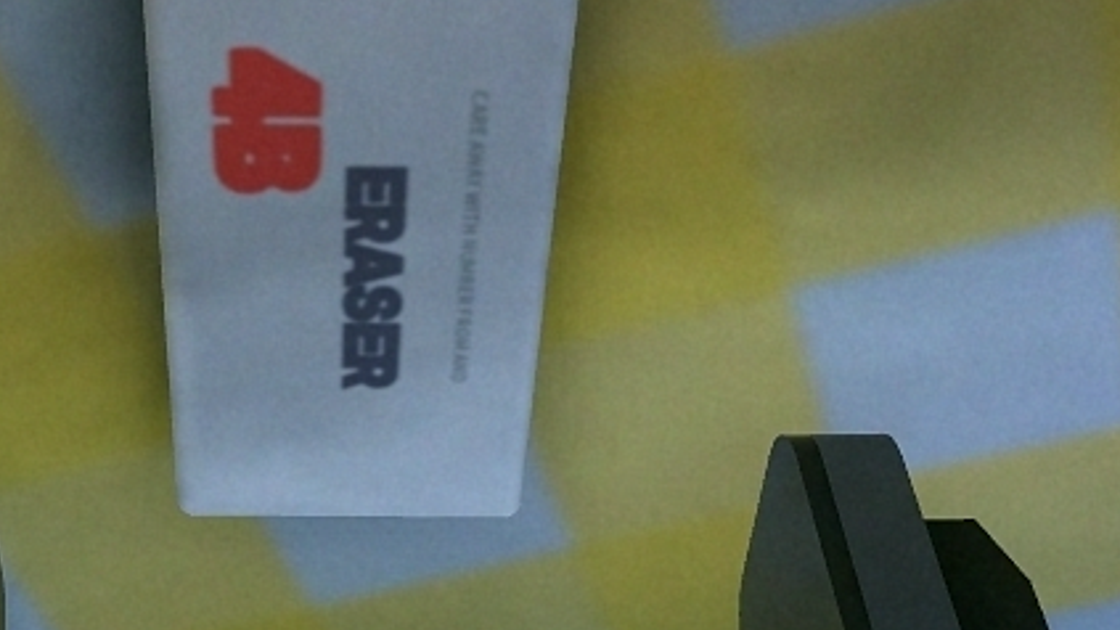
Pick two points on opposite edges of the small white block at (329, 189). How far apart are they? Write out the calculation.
Real size ≈ 3.0 cm
Edge pixels: (156, 189), (555, 189)
Size in the image = 555 − 156 = 399 px
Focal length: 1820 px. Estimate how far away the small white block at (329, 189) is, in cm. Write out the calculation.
Distance from the camera = focal length × real size / size in the image = 1820 × 3.0 / 399 = 13.7 cm
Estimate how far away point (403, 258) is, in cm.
14.2
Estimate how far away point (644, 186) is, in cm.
15.4
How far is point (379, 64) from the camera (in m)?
0.130
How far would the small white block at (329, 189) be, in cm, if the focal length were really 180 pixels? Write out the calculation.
Distance from the camera = focal length × real size / size in the image = 180 × 3.0 / 399 = 1.4 cm
